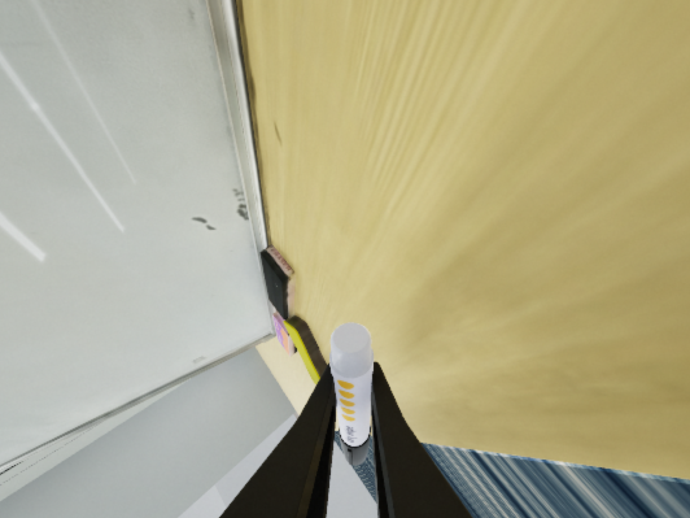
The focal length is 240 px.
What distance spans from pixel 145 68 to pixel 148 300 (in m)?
0.239

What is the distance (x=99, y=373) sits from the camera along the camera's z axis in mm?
346

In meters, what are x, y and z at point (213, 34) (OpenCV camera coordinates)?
(-0.081, -0.139, 0.156)

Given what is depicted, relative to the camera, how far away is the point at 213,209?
25.1 centimetres

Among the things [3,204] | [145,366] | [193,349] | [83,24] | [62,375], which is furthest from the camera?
[193,349]

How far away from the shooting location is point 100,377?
0.353m

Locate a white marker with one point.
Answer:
[354,395]

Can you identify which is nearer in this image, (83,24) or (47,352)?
(83,24)

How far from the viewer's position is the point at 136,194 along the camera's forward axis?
0.671 feet

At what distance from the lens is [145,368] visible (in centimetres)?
39.6

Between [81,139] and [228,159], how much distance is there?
0.086 m

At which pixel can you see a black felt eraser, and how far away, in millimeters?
[279, 275], 299 millimeters

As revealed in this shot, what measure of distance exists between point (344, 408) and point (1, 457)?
0.584 meters

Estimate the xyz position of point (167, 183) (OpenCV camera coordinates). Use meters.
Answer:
(-0.145, -0.062, 0.211)

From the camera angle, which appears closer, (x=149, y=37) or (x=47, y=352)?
(x=149, y=37)

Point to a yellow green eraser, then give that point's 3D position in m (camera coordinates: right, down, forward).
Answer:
(314, 362), at (-0.046, 0.161, 0.381)

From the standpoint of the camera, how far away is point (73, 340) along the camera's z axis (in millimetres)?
282

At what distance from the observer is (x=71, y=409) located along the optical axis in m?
0.374

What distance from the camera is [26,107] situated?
14.4 centimetres

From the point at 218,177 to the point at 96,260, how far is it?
0.127 meters
